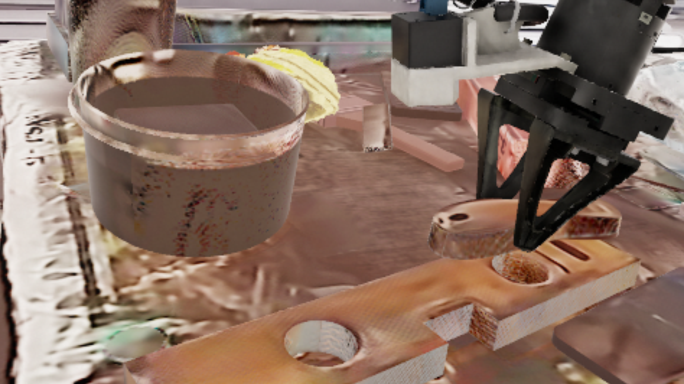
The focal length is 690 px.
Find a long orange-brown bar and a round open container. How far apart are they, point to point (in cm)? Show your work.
Long orange-brown bar: pixel (246, 380), depth ≈ 28.7 cm
Round open container: pixel (212, 146), depth ≈ 38.1 cm
Gap in the image plane ≈ 10.0 cm
Depth gap = 38.1 - 28.7 = 9.4 cm
Distance = sqrt(gap in the image plane^2 + depth gap^2) = sqrt(10.0^2 + 9.4^2) = 13.7 cm
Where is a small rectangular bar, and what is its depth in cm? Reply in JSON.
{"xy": [378, 139], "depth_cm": 60.2}
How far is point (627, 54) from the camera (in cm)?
36.2
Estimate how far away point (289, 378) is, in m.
0.291
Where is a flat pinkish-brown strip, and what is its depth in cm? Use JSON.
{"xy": [417, 147], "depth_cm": 59.9}
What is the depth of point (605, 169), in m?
0.370
